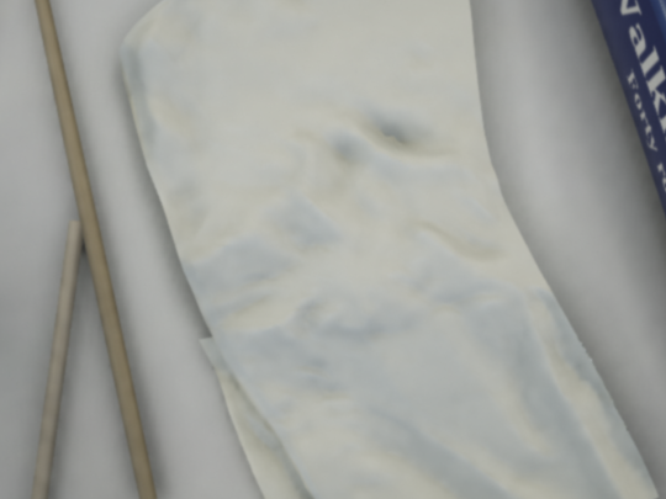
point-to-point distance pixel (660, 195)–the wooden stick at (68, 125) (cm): 18.1
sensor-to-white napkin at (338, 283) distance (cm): 25.3
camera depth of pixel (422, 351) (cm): 25.1
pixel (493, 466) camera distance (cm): 25.1
